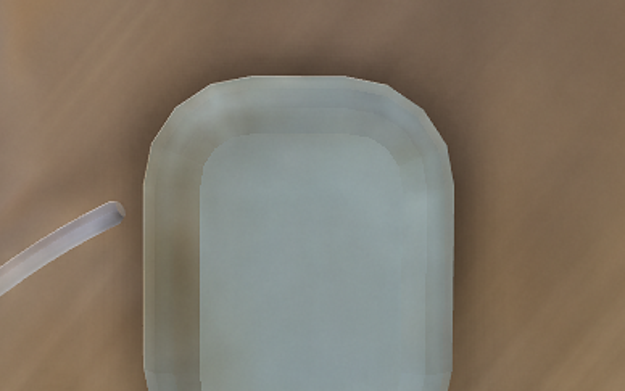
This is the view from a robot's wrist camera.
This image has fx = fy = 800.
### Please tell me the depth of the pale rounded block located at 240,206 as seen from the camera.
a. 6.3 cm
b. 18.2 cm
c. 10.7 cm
c

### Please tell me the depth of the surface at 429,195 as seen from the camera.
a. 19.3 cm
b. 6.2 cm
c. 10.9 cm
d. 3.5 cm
c

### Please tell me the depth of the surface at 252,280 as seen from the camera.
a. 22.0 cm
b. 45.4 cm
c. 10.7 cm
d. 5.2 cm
c

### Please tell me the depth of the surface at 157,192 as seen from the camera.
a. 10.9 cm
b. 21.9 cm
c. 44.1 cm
a

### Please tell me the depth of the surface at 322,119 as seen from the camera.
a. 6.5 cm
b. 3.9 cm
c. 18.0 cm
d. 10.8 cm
d

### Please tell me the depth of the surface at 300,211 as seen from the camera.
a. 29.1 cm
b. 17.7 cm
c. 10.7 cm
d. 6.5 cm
c

